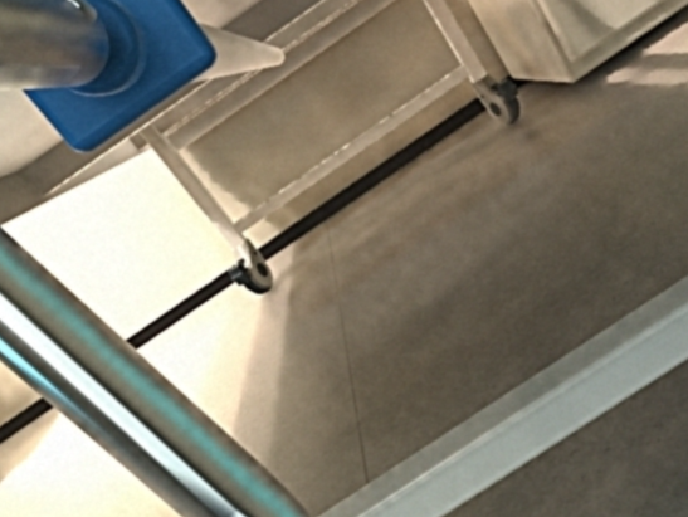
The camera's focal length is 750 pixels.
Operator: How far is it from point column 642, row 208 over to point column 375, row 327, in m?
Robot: 0.47 metres
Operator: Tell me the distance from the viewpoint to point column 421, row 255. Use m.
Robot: 1.40 metres
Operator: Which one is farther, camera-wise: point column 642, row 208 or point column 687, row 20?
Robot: point column 687, row 20
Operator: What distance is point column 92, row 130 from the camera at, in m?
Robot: 0.25 metres
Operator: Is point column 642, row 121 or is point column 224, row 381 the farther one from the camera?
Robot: point column 224, row 381
